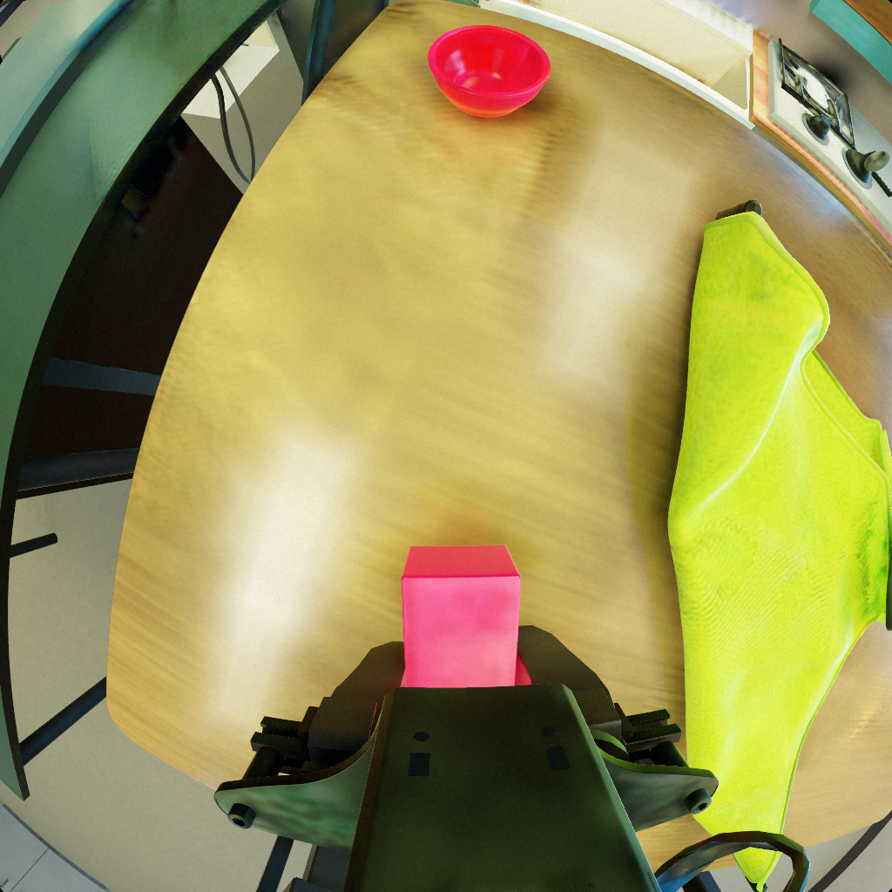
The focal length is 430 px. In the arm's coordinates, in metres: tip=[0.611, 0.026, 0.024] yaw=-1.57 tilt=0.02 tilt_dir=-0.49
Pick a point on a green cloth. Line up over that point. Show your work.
Green cloth: at (767, 658)
Spot straight below the gripper: (455, 623)
Gap right in the picture ≈ 0.141 m
Gap up in the picture ≈ -0.028 m
Picture right, in the arm's axes = (cos(yaw), sin(yaw)) = (cos(-1.57), sin(-1.57)) = (0.001, -1.000)
Picture up, in the arm's axes = (-sin(yaw), cos(yaw)) = (1.000, 0.001)
Move = gap right * picture right + gap up * picture up = 0.141 * (0.001, -1.000) + (-0.028) * (1.000, 0.001) = (-0.028, -0.141) m
New position = tip + move = (0.611, 0.026) + (-0.028, -0.141) = (0.583, -0.115) m
Length of the move = sqrt((-0.028)^2 + (-0.141)^2) = 0.144 m
Lined up already (within 0.02 m)? 0.144 >= 0.02, so no
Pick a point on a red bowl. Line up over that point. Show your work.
Red bowl: at (515, 64)
Spot straight below the gripper: (455, 623)
Gap right in the picture ≈ 0.024 m
Gap up in the picture ≈ 0.227 m
Picture right, in the arm's axes = (cos(yaw), sin(yaw)) = (cos(-1.57), sin(-1.57)) = (0.001, -1.000)
Picture up, in the arm's axes = (-sin(yaw), cos(yaw)) = (1.000, 0.001)
Move = gap right * picture right + gap up * picture up = 0.024 * (0.001, -1.000) + 0.227 * (1.000, 0.001) = (0.227, -0.024) m
New position = tip + move = (0.611, 0.026) + (0.227, -0.024) = (0.838, 0.002) m
Length of the move = sqrt(0.227^2 + (-0.024)^2) = 0.228 m
Lined up already (within 0.02 m)? 0.228 >= 0.02, so no
